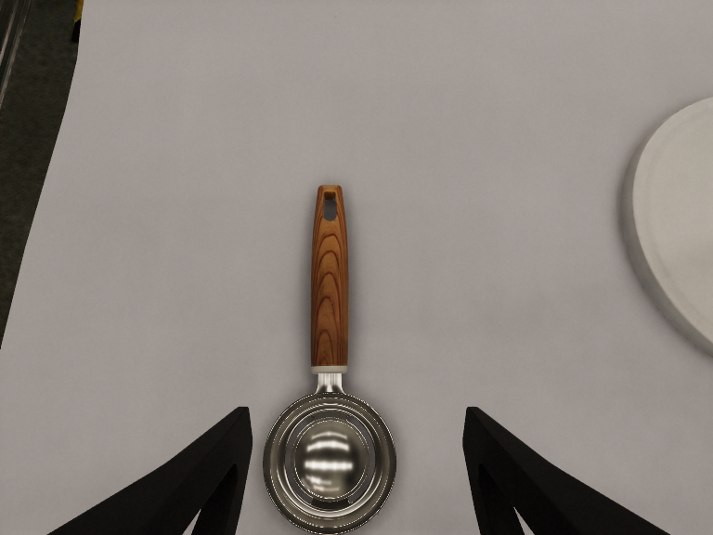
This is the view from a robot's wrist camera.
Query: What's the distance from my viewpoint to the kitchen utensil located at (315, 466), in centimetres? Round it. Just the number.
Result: 23
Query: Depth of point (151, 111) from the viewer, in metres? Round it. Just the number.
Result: 0.30
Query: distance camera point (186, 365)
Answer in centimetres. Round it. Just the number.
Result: 25
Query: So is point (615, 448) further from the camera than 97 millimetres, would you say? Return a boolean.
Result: true
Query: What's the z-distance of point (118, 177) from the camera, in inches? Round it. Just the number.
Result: 11
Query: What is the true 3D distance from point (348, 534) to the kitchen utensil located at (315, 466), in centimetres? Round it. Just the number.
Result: 4
